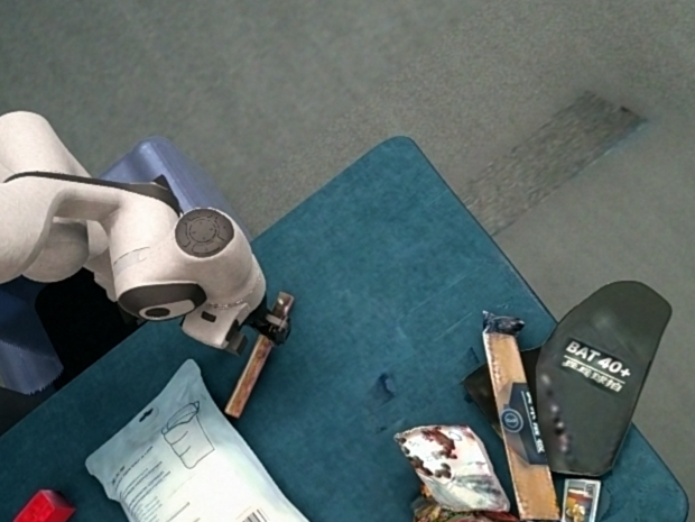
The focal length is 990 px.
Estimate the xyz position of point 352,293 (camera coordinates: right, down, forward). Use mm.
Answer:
(7, 49, 1507)

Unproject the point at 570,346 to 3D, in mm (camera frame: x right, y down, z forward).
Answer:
(298, 115, 1359)

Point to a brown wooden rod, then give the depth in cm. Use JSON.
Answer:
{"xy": [235, 409], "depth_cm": 148.7}

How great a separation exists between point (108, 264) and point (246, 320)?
0.248 m

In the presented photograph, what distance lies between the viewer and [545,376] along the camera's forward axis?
1357 mm

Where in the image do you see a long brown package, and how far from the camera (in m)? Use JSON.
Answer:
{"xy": [519, 451], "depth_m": 1.307}

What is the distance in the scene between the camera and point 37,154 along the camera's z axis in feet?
4.281

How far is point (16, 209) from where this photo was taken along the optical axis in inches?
41.89

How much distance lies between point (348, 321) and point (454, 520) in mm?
340

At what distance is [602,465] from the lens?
129.9 centimetres

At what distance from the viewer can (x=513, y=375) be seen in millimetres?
1340

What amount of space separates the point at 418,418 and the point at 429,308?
16.1 cm

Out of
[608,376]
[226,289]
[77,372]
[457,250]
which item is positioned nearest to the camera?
[226,289]

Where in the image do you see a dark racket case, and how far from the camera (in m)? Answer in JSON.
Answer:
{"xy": [615, 323], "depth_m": 1.349}

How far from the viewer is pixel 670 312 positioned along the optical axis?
1.332 meters

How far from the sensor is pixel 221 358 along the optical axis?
154.5 centimetres

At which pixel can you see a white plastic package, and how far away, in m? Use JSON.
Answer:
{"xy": [206, 478], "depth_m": 1.443}

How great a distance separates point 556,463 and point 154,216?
24.14 inches

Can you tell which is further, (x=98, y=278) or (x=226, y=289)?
(x=98, y=278)

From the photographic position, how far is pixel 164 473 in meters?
1.466

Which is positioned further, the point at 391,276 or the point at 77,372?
the point at 77,372
